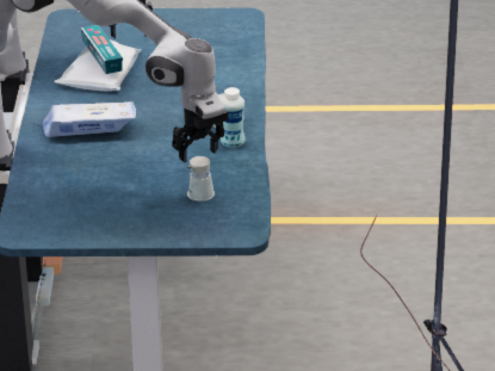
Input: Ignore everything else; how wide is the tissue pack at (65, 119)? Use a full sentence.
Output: The estimated width of the tissue pack at (65, 119) is 0.3 feet.
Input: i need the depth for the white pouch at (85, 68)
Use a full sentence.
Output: From the lens, the white pouch at (85, 68) is about 16.8 feet away.
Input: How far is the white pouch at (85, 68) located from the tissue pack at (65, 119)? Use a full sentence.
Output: The Euclidean distance from the white pouch at (85, 68) to the tissue pack at (65, 119) measures 1.2 feet.
